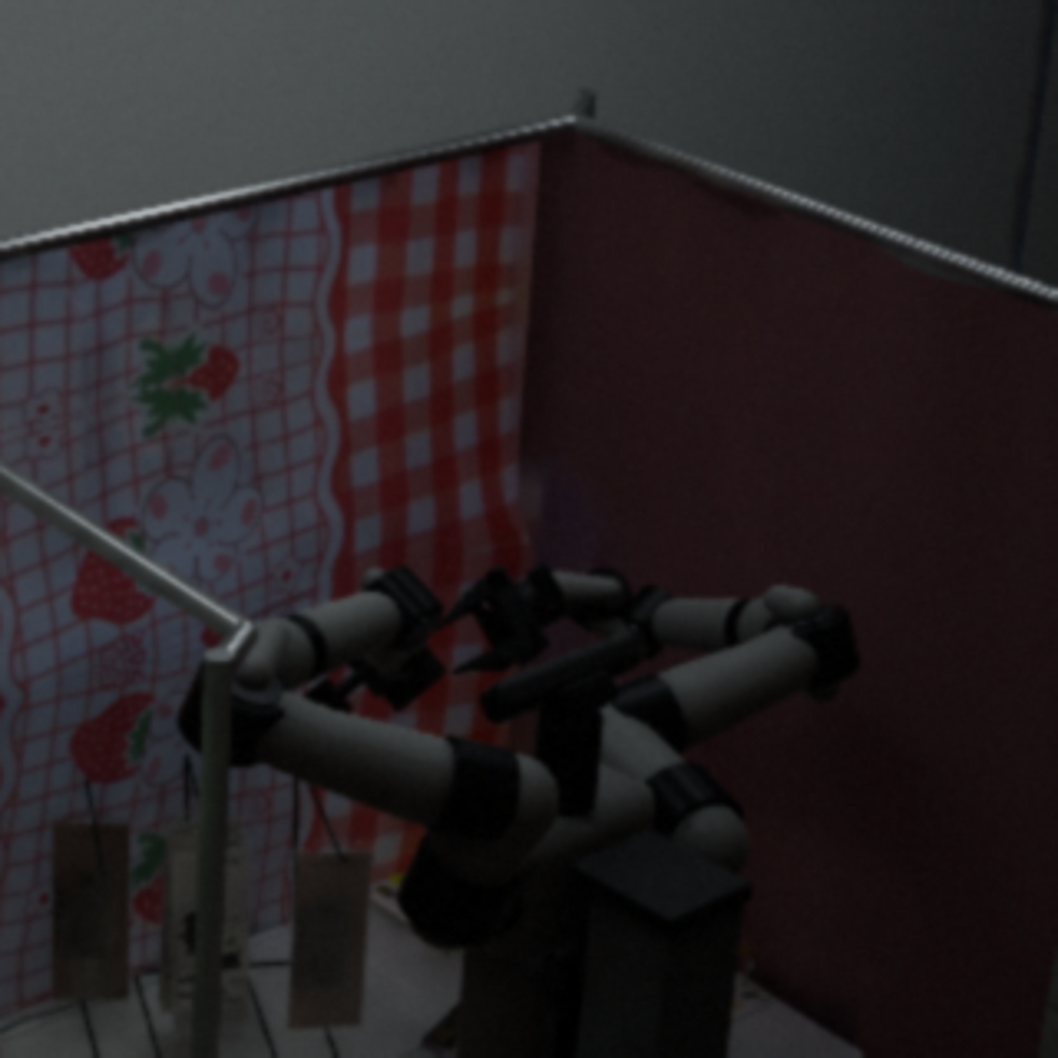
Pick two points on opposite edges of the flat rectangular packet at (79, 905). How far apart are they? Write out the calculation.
Real size ≈ 8.7 cm
Endpoints: (49, 905), (131, 905)
Apparent size = 131 − 49 = 82 px
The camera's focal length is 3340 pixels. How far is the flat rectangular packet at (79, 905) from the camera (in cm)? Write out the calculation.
Depth = focal length × real size / apparent size = 3340 × 8.7 / 82 = 354.4 cm
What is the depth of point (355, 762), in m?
2.888
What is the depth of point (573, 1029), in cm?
308.5
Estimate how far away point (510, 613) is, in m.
3.548
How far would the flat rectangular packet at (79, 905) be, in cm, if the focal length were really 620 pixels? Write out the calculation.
Depth = focal length × real size / apparent size = 620 × 8.7 / 82 = 65.8 cm
